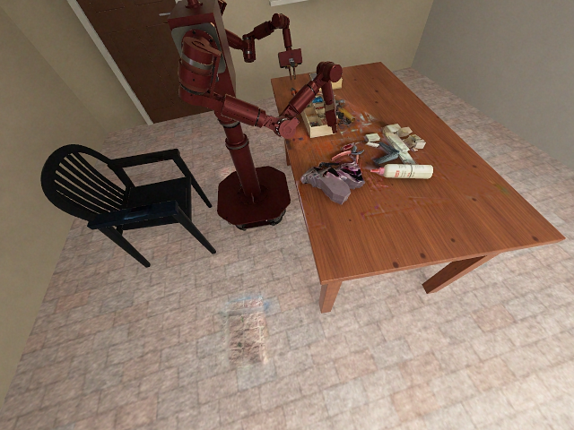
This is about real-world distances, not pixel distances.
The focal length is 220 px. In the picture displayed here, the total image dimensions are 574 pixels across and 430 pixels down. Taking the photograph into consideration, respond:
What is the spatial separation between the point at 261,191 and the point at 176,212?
2.225 ft

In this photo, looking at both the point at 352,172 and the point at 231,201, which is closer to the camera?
the point at 352,172

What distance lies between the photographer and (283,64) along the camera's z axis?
135.8 centimetres

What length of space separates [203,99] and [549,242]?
1.280 meters

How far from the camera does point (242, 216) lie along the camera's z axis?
1592mm

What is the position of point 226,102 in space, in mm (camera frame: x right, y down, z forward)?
(-207, -385, 744)

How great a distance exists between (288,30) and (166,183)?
4.180 feet

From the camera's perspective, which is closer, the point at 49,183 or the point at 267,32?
the point at 49,183

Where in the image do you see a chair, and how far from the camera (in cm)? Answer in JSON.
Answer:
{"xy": [156, 198], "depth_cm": 150.8}

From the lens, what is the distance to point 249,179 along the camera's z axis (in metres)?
1.521

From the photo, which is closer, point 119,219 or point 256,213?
point 119,219

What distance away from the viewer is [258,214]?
159.0cm

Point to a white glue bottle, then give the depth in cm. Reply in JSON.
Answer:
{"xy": [408, 174], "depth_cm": 92.1}

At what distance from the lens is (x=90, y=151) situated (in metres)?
1.356

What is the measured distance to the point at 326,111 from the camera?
96.3 centimetres

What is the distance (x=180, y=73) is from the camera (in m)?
0.659

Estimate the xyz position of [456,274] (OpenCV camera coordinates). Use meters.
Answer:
(0.874, 0.308, 1.123)

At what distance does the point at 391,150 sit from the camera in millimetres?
1039

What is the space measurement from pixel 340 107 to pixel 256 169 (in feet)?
2.806
